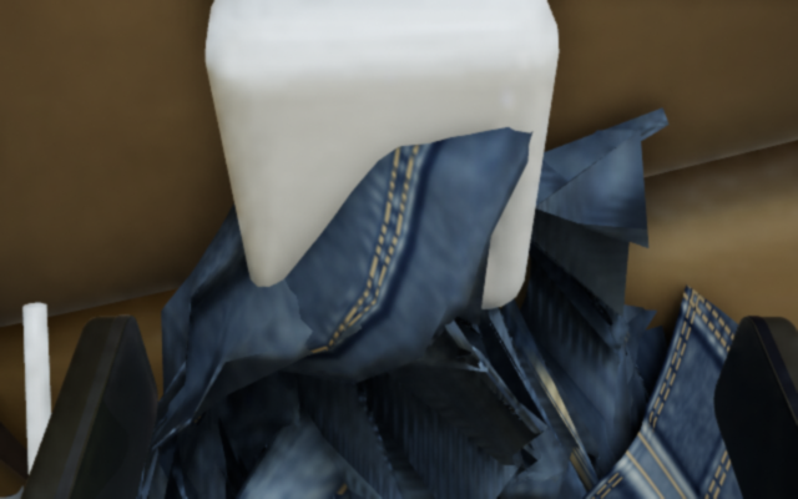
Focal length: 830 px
Align with the point at (x=333, y=348): left or right? Answer in a sentence.
It's left for the point at (x=333, y=348).
is the point at (x=367, y=290) on the gripper's right side
Write 1 for yes and 0 for no.
0
How far would my fingertips travel in a straight line to get to the point at (x=460, y=426)? Answer in a sentence.
I'd put it at 6.5 centimetres.
How far ahead of your fingertips is the point at (x=367, y=290), counting only the way the gripper faces? Tell me briefly.
1.2 centimetres forward.
